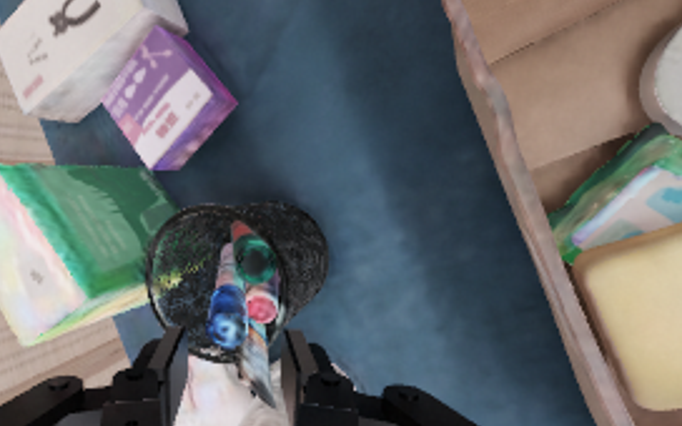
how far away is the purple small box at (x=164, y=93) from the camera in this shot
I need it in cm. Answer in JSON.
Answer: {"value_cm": 27.3}
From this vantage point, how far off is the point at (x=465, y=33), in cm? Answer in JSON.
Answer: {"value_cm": 12.7}
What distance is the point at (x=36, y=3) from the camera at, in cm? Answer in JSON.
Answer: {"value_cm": 27.0}
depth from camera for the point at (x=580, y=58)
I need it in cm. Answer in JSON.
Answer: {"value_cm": 26.0}
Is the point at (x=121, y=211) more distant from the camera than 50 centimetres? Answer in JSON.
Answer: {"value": false}
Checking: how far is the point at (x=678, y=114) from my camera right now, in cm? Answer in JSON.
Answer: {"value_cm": 23.8}
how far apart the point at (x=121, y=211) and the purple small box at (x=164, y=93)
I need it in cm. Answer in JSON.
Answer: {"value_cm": 8.3}
